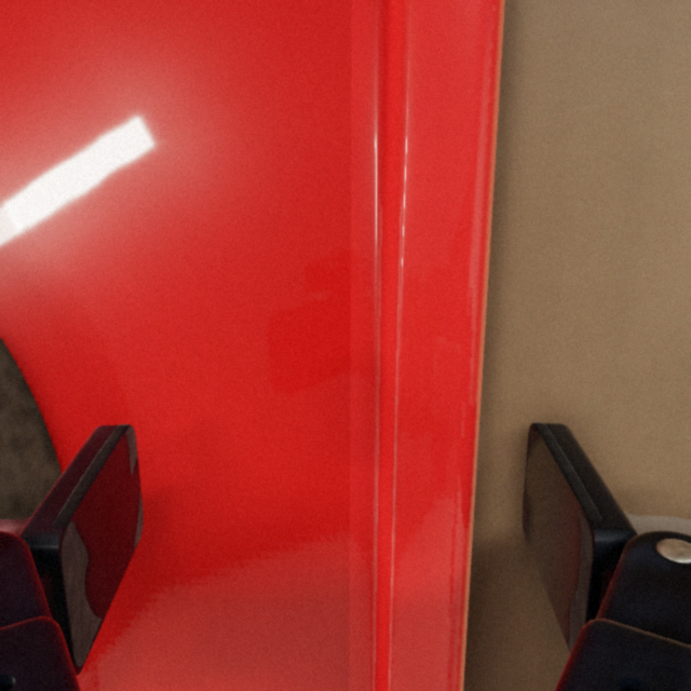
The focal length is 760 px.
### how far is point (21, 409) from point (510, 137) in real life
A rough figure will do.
Roughly 5 inches.

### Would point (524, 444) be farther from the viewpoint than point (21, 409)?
No

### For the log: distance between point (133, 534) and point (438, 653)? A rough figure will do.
Around 2 inches, point to point.

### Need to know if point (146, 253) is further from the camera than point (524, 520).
Yes

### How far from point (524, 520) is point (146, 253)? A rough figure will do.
It's about 4 inches.

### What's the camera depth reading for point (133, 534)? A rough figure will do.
Looks like 5 inches.

